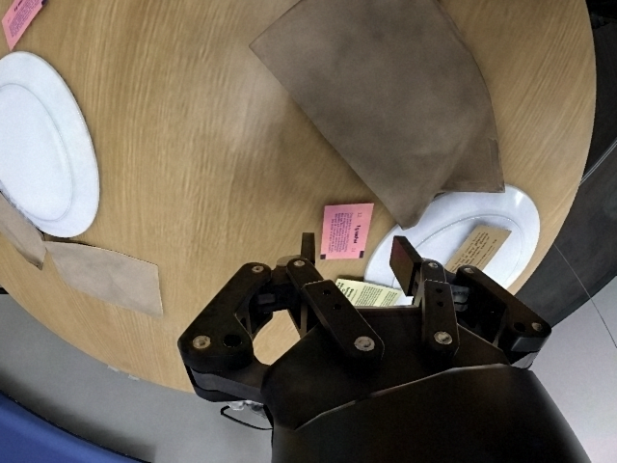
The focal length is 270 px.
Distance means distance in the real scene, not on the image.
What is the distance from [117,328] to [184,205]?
29.0 cm

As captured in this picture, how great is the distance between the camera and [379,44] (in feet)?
0.380

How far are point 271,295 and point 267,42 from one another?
12.8 centimetres

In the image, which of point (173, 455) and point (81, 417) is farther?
point (173, 455)

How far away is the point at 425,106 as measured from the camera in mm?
135

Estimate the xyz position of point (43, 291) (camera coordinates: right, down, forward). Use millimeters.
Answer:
(-420, 96, 280)

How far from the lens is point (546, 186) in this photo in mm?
170

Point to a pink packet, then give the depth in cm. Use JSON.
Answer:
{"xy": [344, 237], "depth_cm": 20.0}

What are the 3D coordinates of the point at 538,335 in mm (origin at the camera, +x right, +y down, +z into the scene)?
(87, 39, 72)

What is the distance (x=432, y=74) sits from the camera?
123 millimetres

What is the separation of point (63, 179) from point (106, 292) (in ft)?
0.537

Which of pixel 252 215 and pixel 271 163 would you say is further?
pixel 252 215

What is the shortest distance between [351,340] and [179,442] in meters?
1.759

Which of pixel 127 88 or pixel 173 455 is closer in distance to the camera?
pixel 127 88

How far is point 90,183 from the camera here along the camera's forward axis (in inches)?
6.44

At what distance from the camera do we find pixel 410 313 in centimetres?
9.4

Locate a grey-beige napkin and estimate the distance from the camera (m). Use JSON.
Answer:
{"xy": [433, 125], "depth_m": 0.142}

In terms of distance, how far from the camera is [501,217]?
0.181m

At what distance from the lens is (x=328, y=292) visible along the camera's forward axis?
9.7cm
